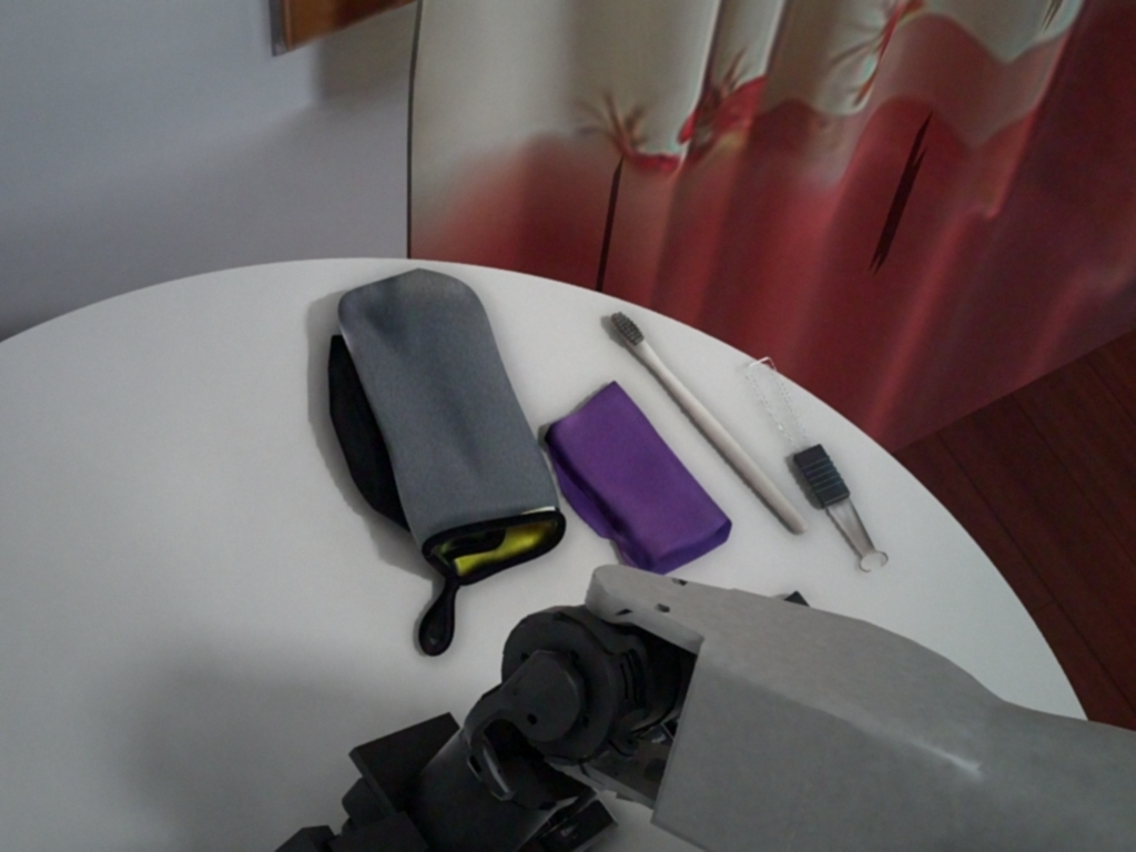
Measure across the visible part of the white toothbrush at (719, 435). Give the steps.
Physical size ≈ 16.8 cm
Edges: (613, 312), (803, 533)
Apparent size = √((803 − 613)² + (533 − 312)²) = 291 px
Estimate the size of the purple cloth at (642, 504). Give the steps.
Physical size ≈ 10.7 cm
Edges: (570, 415), (690, 562)
Apparent size = √((690 − 570)² + (562 − 415)²) = 190 px
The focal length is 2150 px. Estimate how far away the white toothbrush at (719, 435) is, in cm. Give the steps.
Depth = focal length × physical size ÷ apparent size = 2150 × 16.8 ÷ 291 = 124.1 cm
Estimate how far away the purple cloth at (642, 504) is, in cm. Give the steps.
Depth = focal length × physical size ÷ apparent size = 2150 × 10.7 ÷ 190 = 121.1 cm
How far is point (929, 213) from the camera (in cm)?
170.7
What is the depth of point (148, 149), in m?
1.354
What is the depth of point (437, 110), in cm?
130.6
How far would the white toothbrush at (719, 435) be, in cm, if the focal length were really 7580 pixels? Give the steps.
Depth = focal length × physical size ÷ apparent size = 7580 × 16.8 ÷ 291 = 437.6 cm
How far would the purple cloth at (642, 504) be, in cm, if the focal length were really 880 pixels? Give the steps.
Depth = focal length × physical size ÷ apparent size = 880 × 10.7 ÷ 190 = 49.6 cm
